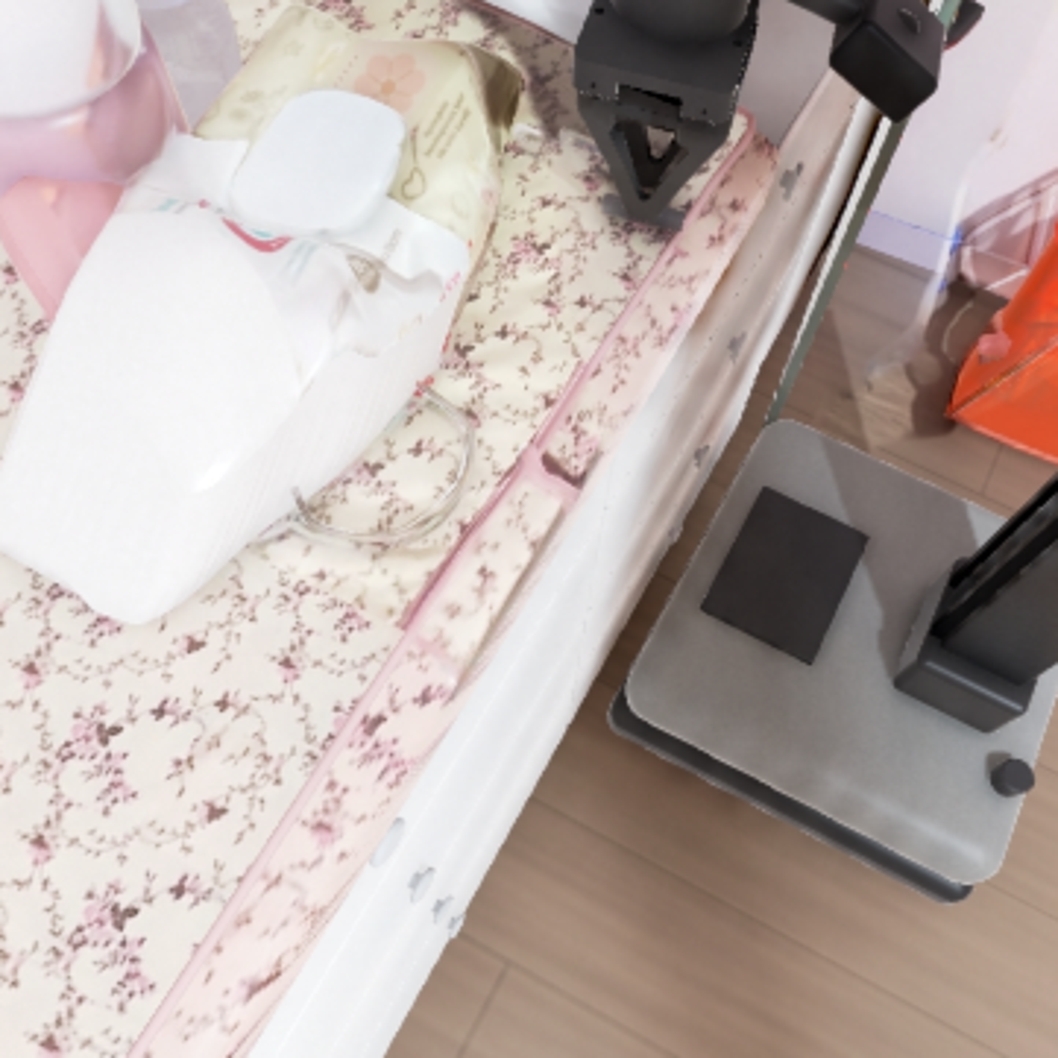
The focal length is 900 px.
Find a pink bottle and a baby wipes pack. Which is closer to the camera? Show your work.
Pink bottle: pixel (68, 200), depth ≈ 36.6 cm
Baby wipes pack: pixel (356, 106), depth ≈ 41.0 cm
Comparison: 36.6 < 41.0
Answer: pink bottle
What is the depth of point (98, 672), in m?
0.36
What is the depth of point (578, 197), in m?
0.48
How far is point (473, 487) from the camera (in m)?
0.40
